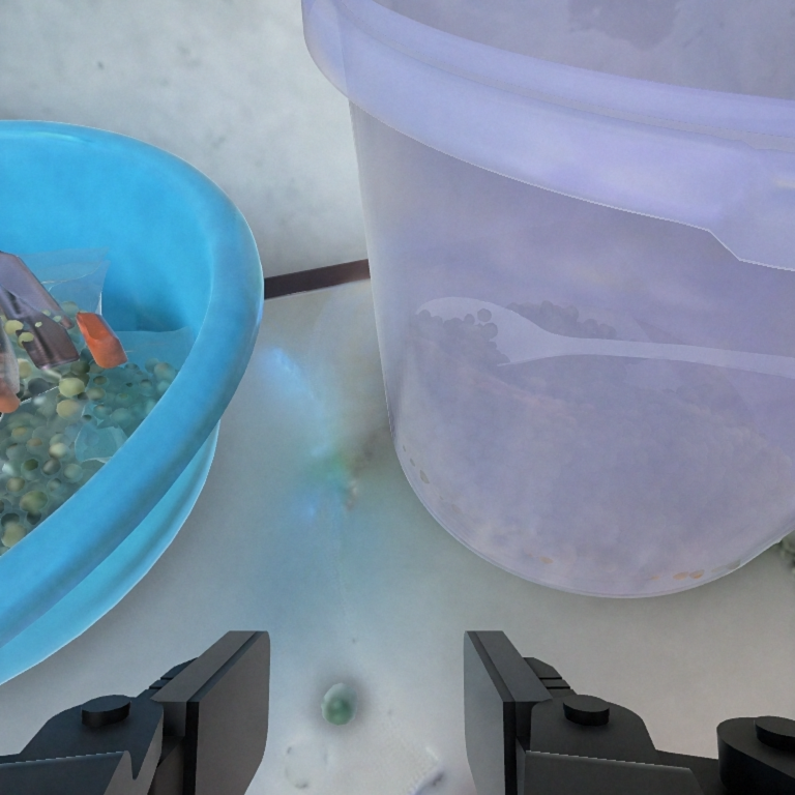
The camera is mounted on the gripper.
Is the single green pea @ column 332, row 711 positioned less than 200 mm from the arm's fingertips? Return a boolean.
true
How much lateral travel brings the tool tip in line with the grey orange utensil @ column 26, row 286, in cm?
14.0 cm to the left
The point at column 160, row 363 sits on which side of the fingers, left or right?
left
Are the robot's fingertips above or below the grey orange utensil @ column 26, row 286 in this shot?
below
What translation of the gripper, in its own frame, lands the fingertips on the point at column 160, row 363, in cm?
8.5 cm to the left, 8.2 cm up and 11.0 cm forward
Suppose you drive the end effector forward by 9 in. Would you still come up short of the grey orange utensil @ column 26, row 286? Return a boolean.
false
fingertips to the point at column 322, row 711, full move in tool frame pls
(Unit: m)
0.018 m to the left, 0.035 m down and 0.087 m forward
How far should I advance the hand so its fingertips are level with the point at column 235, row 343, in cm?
4.8 cm
